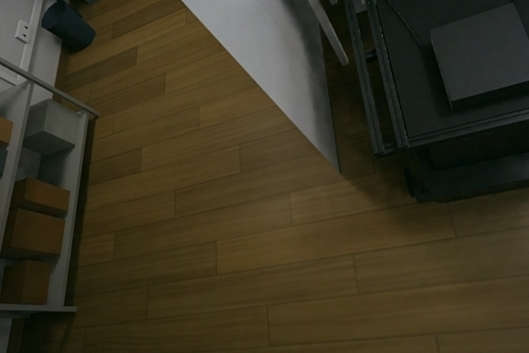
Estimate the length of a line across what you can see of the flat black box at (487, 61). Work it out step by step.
Physical size ≈ 27.0 cm
Edge pixels: (474, 14), (499, 99)
Apparent size = sqrt((499 - 474)^2 + (99 - 14)^2) = 89 px
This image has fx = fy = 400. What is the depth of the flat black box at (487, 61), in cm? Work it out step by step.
Distance = focal length * physical size / apparent size = 400 * 27.0 / 89 = 121.3 cm
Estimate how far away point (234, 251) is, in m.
2.19
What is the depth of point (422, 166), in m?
1.68
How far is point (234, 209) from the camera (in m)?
2.29
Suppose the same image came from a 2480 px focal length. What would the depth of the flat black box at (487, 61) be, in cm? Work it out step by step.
Distance = focal length * physical size / apparent size = 2480 * 27.0 / 89 = 752.4 cm
